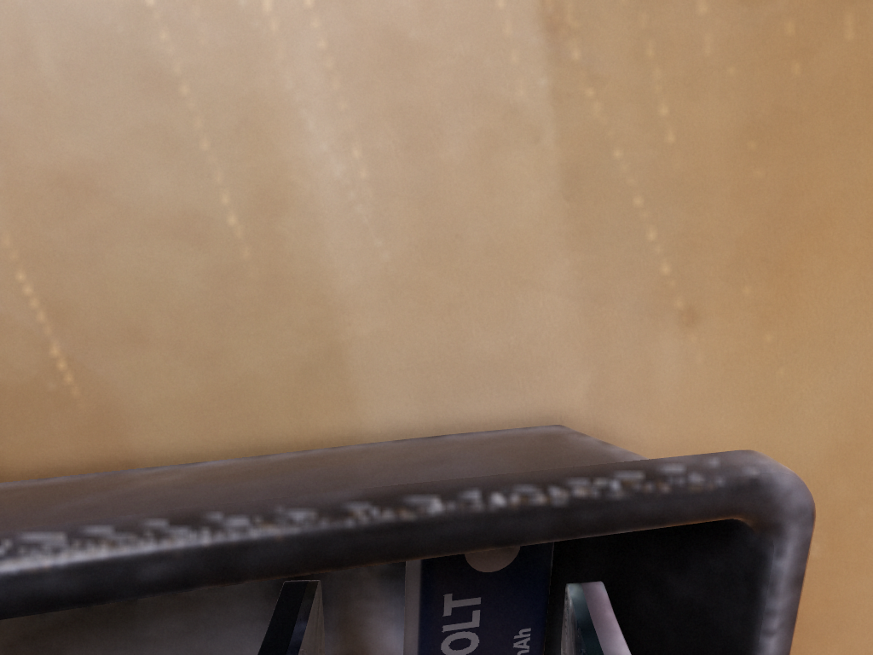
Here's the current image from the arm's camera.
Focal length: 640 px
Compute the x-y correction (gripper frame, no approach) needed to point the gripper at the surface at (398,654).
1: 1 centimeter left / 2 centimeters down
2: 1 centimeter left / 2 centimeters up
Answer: 1
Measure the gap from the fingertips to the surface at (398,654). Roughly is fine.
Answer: 2 centimeters
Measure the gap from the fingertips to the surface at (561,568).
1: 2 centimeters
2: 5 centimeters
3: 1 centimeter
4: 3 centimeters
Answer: 4
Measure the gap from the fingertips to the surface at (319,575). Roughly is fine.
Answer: 3 centimeters
